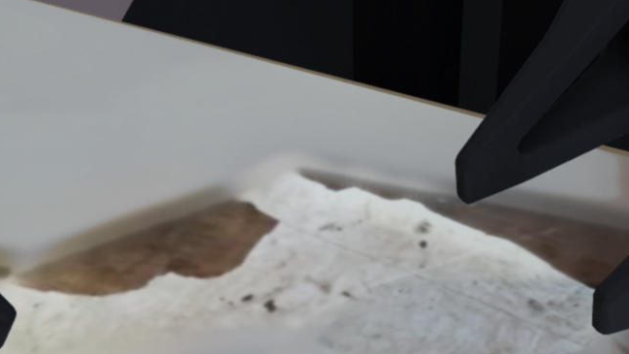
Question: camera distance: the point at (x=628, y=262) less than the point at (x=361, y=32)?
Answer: Yes.

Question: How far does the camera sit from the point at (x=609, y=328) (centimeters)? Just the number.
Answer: 37.2

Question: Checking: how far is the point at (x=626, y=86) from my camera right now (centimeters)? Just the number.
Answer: 42.3

